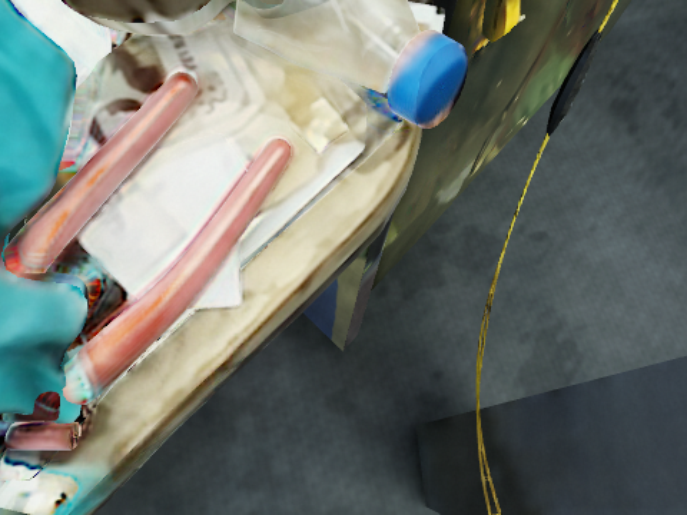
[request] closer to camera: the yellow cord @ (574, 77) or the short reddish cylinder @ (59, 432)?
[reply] The short reddish cylinder
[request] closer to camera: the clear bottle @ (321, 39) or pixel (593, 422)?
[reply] The clear bottle @ (321, 39)
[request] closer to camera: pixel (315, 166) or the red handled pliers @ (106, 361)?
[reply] The red handled pliers @ (106, 361)
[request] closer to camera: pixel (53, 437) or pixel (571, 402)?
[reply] Pixel (53, 437)
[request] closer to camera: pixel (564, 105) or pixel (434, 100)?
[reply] Pixel (434, 100)
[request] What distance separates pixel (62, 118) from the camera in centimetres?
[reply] Approximately 16.7 cm
